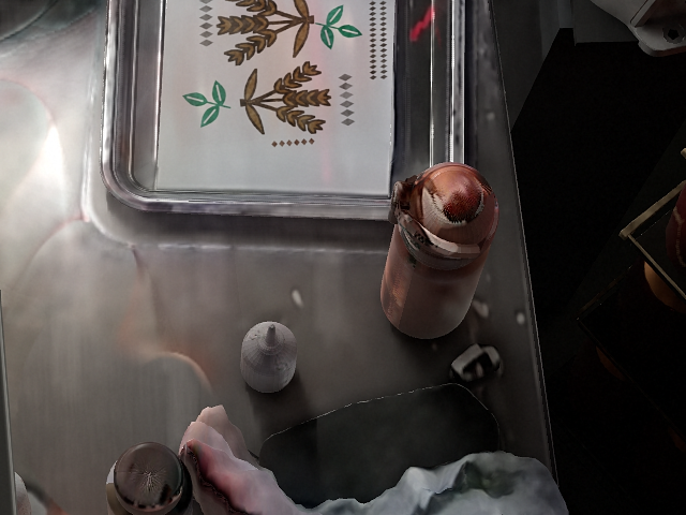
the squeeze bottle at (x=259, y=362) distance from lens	186cm
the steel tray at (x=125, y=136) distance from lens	196cm
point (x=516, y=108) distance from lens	220cm
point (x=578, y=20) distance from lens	202cm
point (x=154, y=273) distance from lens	194cm
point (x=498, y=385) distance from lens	193cm
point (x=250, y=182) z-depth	196cm
